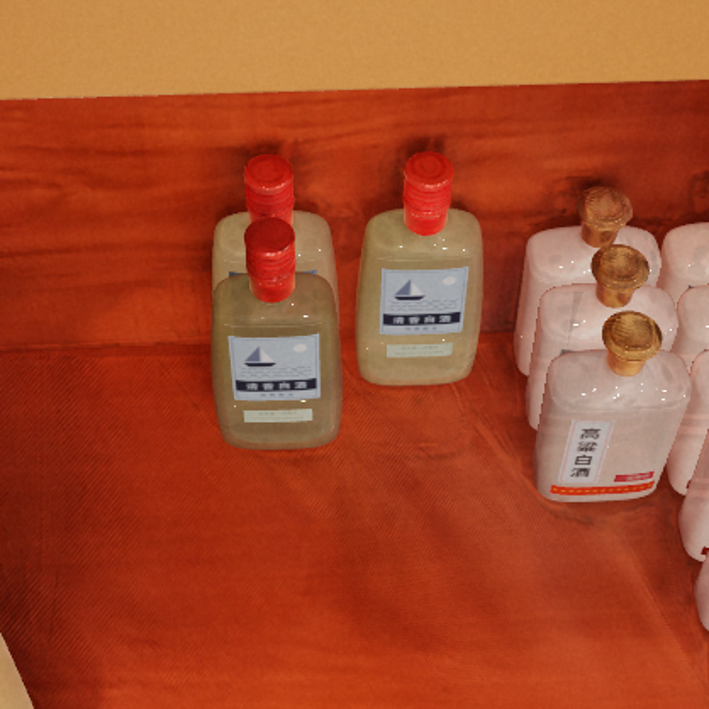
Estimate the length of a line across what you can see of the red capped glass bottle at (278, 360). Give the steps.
Real span ≈ 6.2 cm
Edge pixels: (210, 360), (340, 360)
Span in pixels = 340 - 210 = 130 px
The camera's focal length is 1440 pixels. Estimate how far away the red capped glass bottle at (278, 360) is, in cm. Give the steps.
Depth = focal length × real span / span in pixels = 1440 × 6.2 / 130 = 68.7 cm
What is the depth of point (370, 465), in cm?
74.3
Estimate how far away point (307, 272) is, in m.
0.69
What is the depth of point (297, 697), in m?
0.67
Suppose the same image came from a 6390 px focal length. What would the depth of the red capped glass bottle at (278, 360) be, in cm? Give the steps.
Depth = focal length × real span / span in pixels = 6390 × 6.2 / 130 = 304.8 cm
